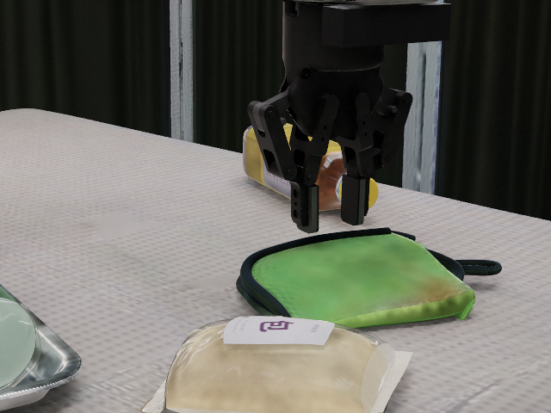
1. From the spot at (198, 124), how far is the spot at (227, 107)?
[1] 0.18 metres
[2] 0.09 metres
[3] 0.13 metres
[4] 0.27 metres
[2] 0.09 metres
2. Say which is nearer to the lens: the green cloth at pixel (396, 284) or the spot at (282, 77).
[1] the green cloth at pixel (396, 284)
[2] the spot at (282, 77)
[1] the green cloth at pixel (396, 284)
3. Camera distance of the spot at (281, 244)?
[1] 1.83 metres
[2] 0.55 metres
[3] 1.23 metres
[4] 0.82 metres
[4] 0.82 metres
4. Please determine how far apart the spot at (277, 37) and the green cloth at pixel (396, 284) are.
[1] 0.93 metres
[2] 1.80 metres
[1] 0.93 metres
5. How far does the spot at (281, 244) sit from the spot at (282, 77)?
[1] 2.82 metres
[2] 0.86 metres
[3] 1.56 metres
[4] 5.11 metres
[2] 0.86 metres
6. In three-dimensional space, how far apart are the spot at (160, 26) and the spot at (72, 37)?
[1] 0.67 metres
[2] 0.15 metres
[3] 0.24 metres
[4] 0.40 metres
[2] 0.15 metres
7. Find the distance between the spot at (160, 26) and the camera.
[1] 0.36 metres
[2] 0.61 metres
[3] 1.80 metres
[4] 1.05 metres
[3] 1.80 metres
